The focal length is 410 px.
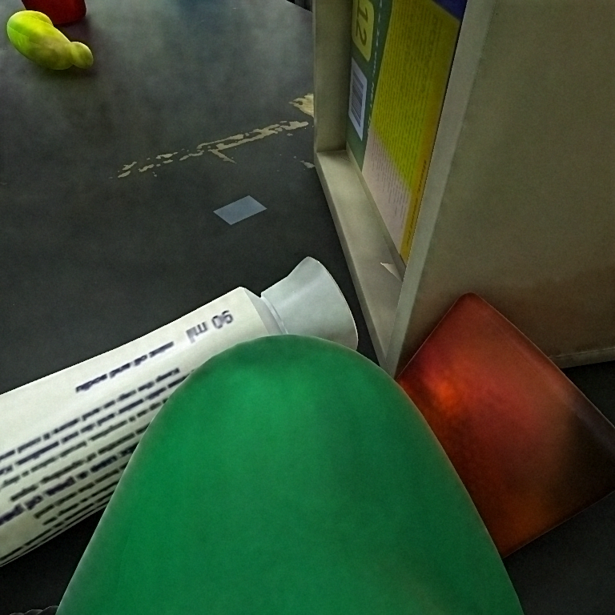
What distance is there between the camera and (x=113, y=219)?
0.617 ft

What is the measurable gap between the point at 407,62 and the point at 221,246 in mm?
97

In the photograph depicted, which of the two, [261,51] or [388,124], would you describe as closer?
[388,124]

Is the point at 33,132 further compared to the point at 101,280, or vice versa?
the point at 33,132

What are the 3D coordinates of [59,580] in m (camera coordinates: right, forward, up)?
(-0.058, 0.097, -0.064)

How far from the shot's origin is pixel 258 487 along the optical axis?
4.6 centimetres

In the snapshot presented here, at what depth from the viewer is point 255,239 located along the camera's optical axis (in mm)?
177

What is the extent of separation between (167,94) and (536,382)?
0.288 m

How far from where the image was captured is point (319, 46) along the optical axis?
168 millimetres

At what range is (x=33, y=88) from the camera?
0.947ft

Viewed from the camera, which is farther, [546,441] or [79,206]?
[79,206]

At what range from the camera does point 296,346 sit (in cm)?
6.9

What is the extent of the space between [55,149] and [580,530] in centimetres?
28.4

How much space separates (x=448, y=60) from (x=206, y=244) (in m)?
0.115

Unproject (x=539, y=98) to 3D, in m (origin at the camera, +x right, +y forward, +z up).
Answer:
(0.035, 0.062, 0.031)

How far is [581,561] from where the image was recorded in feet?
0.321

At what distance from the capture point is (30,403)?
9.1 cm
